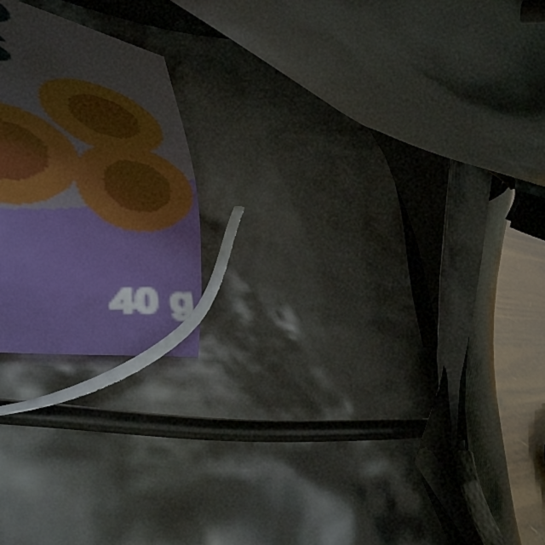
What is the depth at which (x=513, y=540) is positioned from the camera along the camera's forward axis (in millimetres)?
191

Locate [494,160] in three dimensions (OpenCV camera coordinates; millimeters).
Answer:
(43, -22, 127)

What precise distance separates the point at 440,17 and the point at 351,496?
13.2cm

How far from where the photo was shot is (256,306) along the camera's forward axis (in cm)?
21.0

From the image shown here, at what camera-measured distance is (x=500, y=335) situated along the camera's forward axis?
1.403 feet

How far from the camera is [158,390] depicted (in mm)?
167

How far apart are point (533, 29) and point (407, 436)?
0.132 m

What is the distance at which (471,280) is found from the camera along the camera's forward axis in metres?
0.192

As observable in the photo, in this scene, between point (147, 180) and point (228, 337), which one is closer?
point (147, 180)

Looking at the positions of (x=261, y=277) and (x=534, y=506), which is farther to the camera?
(x=534, y=506)

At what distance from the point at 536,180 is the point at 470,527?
8.8 cm

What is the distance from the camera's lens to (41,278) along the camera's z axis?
0.142m

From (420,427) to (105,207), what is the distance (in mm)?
109

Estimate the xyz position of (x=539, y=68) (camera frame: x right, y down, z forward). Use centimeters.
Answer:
(3.7, -2.8, 9.0)

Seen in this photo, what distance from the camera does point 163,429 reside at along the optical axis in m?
0.158

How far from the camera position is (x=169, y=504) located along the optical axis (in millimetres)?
154

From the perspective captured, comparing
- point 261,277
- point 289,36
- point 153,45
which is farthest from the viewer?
point 153,45

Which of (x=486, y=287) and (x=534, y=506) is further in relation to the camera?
(x=534, y=506)

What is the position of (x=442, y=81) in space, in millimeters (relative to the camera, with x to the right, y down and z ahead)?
(27, -30, 104)

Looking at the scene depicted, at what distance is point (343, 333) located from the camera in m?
0.211

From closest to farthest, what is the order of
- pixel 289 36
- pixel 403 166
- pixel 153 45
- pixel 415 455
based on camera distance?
1. pixel 289 36
2. pixel 415 455
3. pixel 153 45
4. pixel 403 166

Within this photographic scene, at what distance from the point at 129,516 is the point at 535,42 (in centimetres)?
12.5
